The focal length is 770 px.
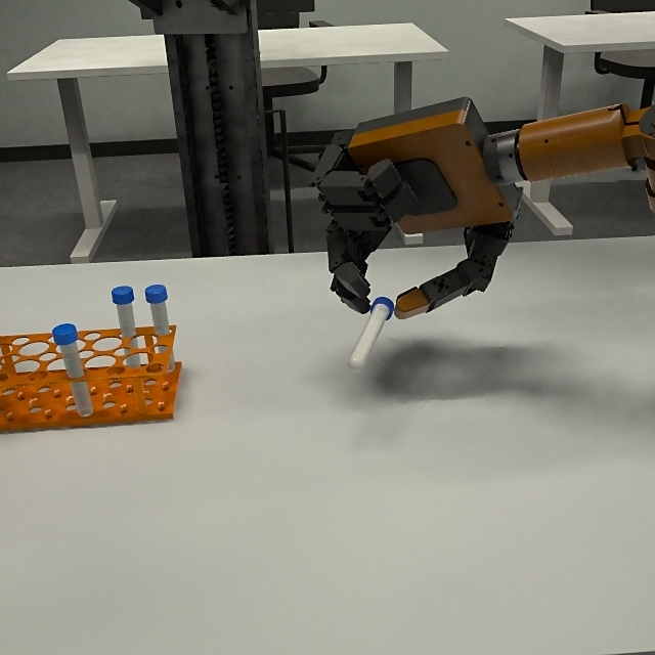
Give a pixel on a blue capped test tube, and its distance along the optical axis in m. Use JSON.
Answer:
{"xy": [72, 369], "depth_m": 0.724}

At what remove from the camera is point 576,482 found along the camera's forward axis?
0.653 m

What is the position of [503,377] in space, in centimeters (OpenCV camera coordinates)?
(18.3, 5.2, 80.1)

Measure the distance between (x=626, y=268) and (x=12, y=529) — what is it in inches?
31.61

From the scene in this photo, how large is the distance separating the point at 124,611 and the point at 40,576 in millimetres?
80

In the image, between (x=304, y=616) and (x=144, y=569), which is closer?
(x=304, y=616)

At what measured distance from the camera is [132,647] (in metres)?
0.522

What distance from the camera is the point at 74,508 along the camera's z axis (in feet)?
2.121

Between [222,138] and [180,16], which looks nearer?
[180,16]

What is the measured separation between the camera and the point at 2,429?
2.447ft

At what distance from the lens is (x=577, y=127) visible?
0.619 meters

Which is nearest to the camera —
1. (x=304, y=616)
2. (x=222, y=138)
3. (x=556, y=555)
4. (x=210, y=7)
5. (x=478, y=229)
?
(x=304, y=616)

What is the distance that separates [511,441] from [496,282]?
33.9cm

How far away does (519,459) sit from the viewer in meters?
0.683

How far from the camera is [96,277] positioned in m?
1.057

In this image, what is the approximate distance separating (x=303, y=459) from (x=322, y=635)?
193 mm

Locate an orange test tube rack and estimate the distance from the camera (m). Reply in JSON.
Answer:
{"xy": [23, 398], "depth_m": 0.792}

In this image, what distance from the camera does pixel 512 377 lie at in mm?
801

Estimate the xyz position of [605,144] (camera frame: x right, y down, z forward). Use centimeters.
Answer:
(21.9, -14.4, 60.7)
